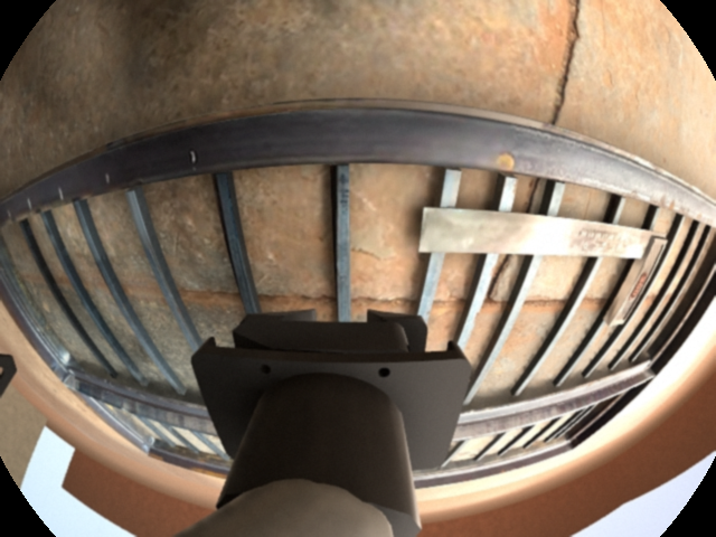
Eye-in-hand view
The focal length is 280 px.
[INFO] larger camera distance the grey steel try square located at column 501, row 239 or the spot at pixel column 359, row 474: the grey steel try square located at column 501, row 239
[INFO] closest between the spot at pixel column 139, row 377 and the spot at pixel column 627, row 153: the spot at pixel column 627, row 153
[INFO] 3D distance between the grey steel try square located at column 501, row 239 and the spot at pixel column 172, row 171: 21.9 centimeters
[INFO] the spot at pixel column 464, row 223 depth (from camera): 17.2 centimeters
